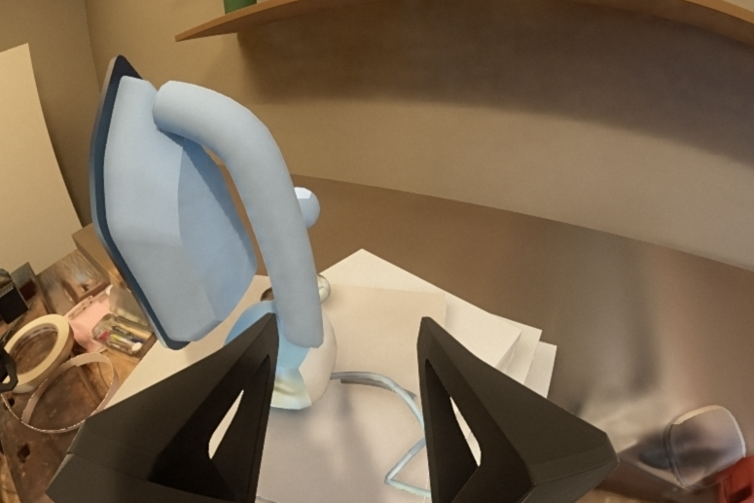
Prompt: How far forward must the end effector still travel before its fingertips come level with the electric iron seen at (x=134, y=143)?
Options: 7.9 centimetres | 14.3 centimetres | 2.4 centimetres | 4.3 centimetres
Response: 7.9 centimetres

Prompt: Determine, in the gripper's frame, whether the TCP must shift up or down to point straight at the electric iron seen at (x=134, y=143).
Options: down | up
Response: up

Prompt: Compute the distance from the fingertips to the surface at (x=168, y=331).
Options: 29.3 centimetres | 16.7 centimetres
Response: 16.7 centimetres

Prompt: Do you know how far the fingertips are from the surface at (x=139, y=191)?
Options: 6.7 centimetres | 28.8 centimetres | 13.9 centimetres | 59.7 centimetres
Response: 13.9 centimetres

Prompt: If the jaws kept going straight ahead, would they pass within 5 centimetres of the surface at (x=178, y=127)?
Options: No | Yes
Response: No

